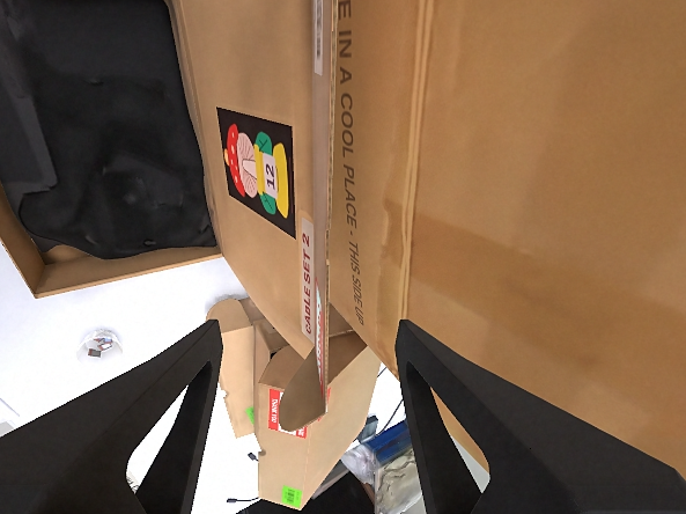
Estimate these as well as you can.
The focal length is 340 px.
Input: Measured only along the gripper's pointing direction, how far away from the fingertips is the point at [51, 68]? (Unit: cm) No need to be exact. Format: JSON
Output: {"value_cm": 27}
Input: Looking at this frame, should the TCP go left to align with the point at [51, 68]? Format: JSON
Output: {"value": true}
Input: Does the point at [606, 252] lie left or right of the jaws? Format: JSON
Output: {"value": "right"}
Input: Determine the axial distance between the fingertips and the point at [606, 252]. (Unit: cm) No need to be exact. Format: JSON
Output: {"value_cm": 2}
